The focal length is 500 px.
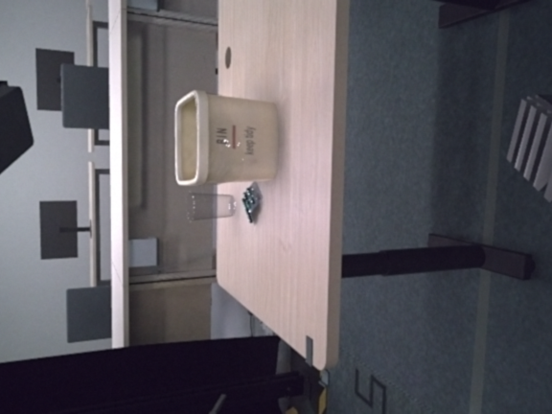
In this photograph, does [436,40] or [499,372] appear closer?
[499,372]

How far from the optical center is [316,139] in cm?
76.2

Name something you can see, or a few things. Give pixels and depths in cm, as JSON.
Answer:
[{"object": "cream square bin", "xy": [252, 133], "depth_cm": 88.2}, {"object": "clear plastic cup", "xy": [198, 211], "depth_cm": 110.4}]

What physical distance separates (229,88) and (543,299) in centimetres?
85.3

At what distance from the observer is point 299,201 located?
2.703 feet

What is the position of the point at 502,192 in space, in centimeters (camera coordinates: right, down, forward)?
(55.0, -3.6, 120.3)

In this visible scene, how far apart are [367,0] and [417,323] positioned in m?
1.098

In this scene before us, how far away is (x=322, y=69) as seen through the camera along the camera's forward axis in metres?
0.740

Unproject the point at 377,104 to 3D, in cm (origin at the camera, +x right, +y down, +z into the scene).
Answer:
(34.2, -34.5, 169.4)

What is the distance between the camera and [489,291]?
4.093 ft

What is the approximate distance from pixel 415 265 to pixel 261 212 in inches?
15.39

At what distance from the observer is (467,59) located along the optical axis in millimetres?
1304

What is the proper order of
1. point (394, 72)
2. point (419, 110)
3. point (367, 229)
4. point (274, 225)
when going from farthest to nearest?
point (367, 229), point (394, 72), point (419, 110), point (274, 225)

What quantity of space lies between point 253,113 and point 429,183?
29.67 inches

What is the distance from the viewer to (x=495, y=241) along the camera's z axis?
4.020ft

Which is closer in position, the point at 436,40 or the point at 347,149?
the point at 436,40

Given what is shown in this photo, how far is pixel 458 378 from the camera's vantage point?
1355 millimetres

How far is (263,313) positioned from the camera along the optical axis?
3.252 feet
